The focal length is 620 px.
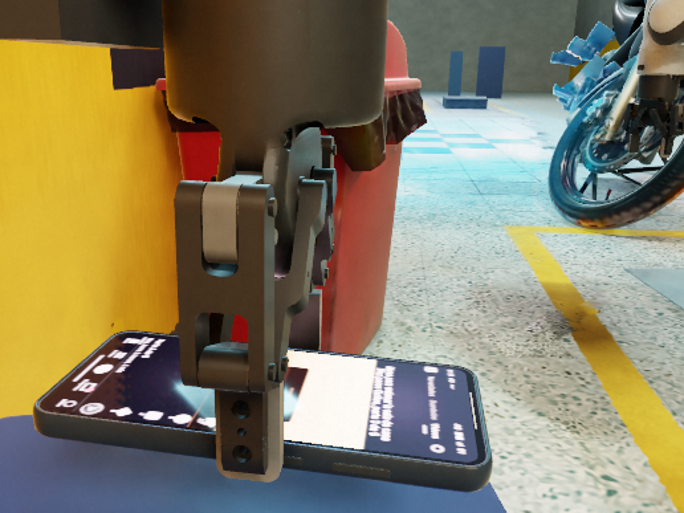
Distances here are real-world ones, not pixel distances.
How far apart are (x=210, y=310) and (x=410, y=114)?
0.85m

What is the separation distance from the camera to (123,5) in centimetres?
21.0

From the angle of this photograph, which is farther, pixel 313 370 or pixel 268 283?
pixel 313 370

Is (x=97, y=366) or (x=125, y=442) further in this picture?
(x=97, y=366)

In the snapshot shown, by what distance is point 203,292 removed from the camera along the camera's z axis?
0.17m

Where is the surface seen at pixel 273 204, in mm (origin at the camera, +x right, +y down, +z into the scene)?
(-18, -13, 161)

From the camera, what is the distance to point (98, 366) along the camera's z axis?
258 mm

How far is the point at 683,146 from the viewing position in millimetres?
1698

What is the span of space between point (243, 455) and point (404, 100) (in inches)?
32.11

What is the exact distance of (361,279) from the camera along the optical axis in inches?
38.41

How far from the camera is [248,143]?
0.606ft

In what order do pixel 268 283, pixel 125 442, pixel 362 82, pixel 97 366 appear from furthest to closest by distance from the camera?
1. pixel 97 366
2. pixel 125 442
3. pixel 362 82
4. pixel 268 283

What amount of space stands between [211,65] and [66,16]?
4.3 cm

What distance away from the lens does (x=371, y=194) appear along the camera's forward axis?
947mm

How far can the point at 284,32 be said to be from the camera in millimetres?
176

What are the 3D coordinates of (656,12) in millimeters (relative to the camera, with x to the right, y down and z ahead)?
(560, -434, 1112)

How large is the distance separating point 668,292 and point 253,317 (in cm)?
144.2

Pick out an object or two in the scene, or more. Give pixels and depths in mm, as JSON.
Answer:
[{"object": "black smartphone", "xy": [373, 395], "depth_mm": 249}]
